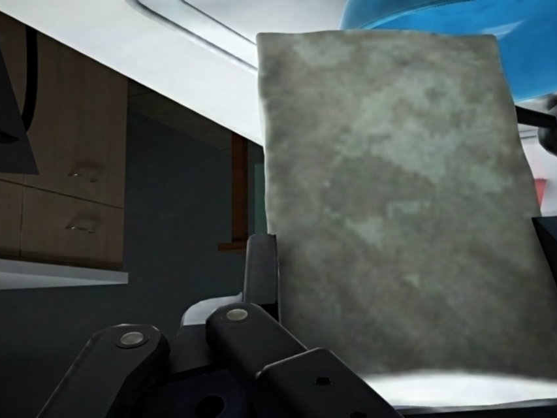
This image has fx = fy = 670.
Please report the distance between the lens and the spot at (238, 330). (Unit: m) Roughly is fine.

That's 0.12 meters.

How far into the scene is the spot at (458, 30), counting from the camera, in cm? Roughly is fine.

The depth is 32 centimeters.

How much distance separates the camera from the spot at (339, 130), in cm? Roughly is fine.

About 18 centimeters from the camera.

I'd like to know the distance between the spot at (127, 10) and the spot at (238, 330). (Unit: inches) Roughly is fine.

Estimated: 9 inches.

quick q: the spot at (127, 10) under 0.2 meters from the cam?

no

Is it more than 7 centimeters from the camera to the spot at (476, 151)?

yes

